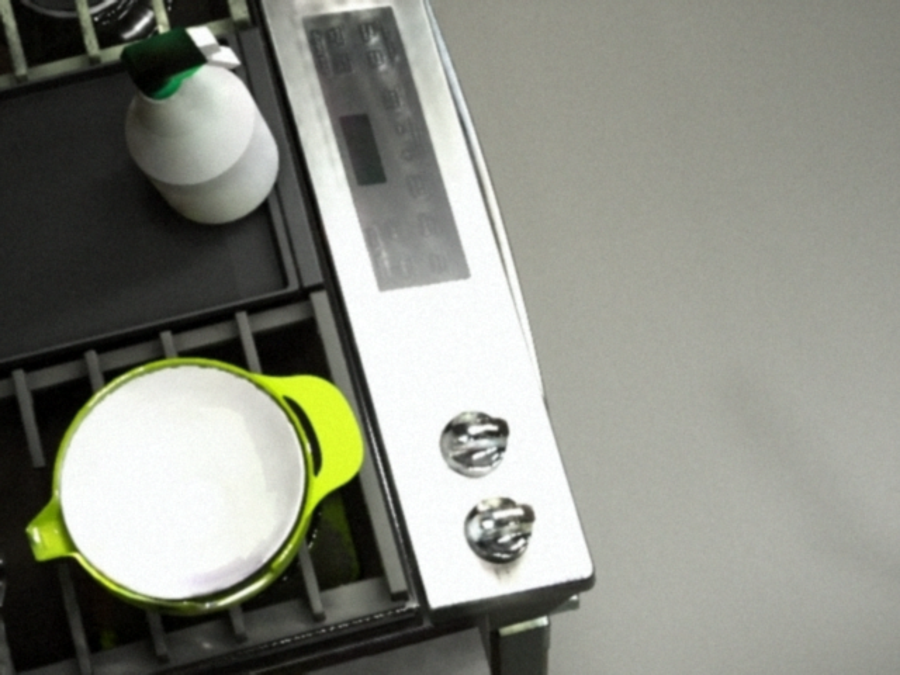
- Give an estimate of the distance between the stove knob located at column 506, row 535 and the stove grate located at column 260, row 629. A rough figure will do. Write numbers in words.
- Twenty centimetres
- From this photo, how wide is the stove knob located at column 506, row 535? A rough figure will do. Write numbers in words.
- Five centimetres
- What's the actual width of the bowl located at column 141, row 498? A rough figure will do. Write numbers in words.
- Eighteen centimetres
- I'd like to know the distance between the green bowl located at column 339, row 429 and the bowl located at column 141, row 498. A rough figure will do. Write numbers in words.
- Sixteen centimetres
